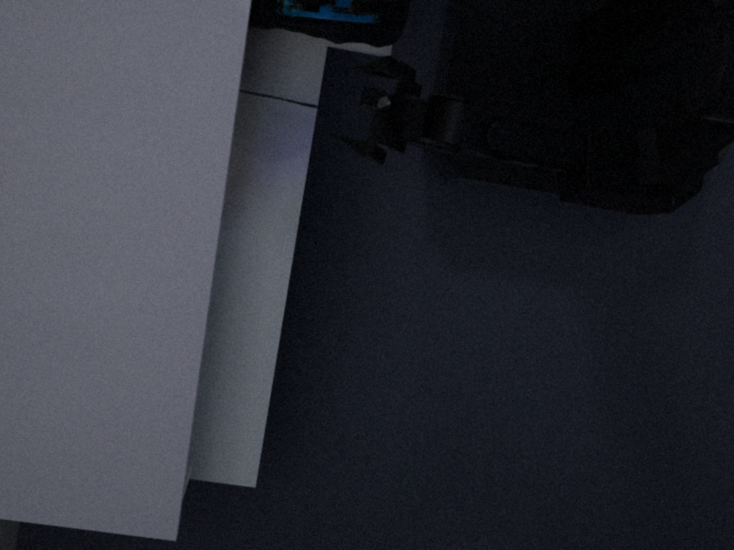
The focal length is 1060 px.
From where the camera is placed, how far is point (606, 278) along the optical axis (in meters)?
2.578

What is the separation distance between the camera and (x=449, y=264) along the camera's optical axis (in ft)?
8.336

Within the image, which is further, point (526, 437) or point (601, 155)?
point (526, 437)

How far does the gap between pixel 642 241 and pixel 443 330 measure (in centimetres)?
53.9

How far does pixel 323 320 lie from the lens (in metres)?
2.520

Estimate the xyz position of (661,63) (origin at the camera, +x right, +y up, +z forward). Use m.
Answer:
(0.526, 0.379, 1.875)

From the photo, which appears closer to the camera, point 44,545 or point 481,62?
point 481,62

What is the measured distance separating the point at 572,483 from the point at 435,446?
35.7 cm

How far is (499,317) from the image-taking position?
2559 millimetres

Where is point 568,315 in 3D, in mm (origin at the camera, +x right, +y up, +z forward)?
(493, -100, 2575)

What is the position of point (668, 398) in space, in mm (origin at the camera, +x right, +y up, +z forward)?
(749, -307, 2610)

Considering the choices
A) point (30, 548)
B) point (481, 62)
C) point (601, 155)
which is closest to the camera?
point (601, 155)

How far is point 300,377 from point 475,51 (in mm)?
864

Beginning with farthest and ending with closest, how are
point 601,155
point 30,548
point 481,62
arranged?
point 30,548
point 481,62
point 601,155

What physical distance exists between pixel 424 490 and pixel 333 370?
0.370 m

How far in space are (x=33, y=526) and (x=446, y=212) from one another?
121.6cm

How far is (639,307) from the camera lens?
2590 mm

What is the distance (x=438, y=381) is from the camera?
100.55 inches

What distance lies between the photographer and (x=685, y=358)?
260.8 centimetres

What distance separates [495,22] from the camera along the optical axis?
227.6 cm

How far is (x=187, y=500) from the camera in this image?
8.247ft

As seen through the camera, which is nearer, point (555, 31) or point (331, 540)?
point (555, 31)

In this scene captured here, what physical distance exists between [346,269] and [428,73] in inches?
19.95
